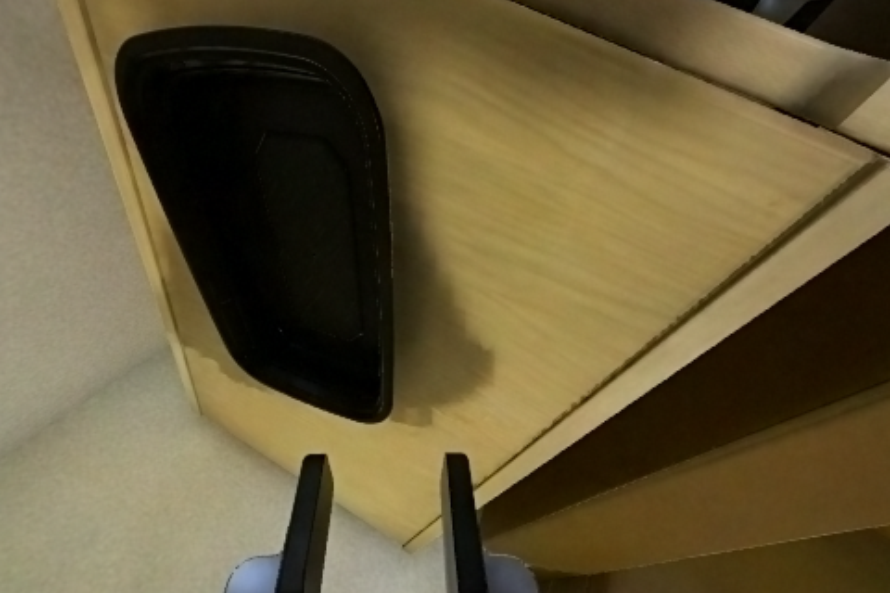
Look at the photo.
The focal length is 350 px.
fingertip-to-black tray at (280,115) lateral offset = Left: 6 centimeters.
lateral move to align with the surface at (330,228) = Left: 4 centimeters.
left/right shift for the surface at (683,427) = Right: 23 centimeters.
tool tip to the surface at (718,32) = 20 centimeters.
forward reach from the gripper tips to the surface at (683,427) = 10 centimeters.
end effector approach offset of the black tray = 16 centimeters.
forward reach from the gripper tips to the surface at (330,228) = 15 centimeters.
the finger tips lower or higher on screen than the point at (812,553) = Higher.
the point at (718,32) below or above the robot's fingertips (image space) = Above.
